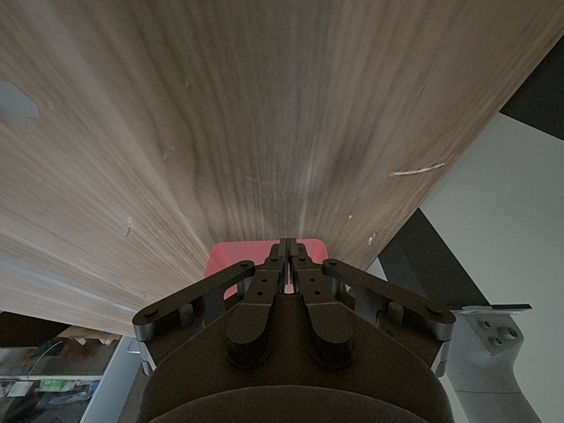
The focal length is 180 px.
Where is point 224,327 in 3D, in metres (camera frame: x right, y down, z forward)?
(-0.021, 0.043, 0.064)

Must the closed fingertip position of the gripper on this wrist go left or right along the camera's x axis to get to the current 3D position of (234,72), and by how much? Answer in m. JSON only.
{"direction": "left", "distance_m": 0.027}

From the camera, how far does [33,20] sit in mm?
67

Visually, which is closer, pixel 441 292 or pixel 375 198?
pixel 375 198

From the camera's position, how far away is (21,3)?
6.4 cm

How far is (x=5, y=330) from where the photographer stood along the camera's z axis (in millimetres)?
583

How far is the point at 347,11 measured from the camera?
0.07 metres

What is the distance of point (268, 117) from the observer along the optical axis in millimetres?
95

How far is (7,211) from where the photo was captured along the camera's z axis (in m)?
0.15

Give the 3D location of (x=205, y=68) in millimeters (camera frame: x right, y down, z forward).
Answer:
(-34, -64, 79)

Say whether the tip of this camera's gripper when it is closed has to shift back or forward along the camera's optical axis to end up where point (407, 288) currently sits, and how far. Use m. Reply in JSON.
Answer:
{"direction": "forward", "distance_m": 0.350}

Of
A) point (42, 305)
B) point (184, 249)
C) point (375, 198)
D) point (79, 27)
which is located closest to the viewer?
point (79, 27)

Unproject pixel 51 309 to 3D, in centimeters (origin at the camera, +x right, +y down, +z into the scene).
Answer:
(-49.9, 21.3, 37.9)

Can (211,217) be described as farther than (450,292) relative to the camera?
No

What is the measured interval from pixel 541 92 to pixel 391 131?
0.34 meters

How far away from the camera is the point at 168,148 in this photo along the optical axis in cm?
10.7

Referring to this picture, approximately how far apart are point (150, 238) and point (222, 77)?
0.564 ft

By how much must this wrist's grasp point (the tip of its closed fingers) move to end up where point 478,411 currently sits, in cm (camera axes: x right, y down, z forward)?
(37.6, 35.3, 19.0)

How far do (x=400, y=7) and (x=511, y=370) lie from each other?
0.65m

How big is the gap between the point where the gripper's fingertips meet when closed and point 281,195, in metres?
0.05

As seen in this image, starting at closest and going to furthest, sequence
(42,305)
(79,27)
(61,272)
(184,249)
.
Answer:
(79,27) < (184,249) < (61,272) < (42,305)

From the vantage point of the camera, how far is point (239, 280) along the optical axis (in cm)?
9.7

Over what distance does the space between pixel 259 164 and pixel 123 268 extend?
24.9cm

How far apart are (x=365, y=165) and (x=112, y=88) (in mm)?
145

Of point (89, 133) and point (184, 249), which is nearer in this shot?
point (89, 133)

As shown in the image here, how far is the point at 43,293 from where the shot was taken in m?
0.30
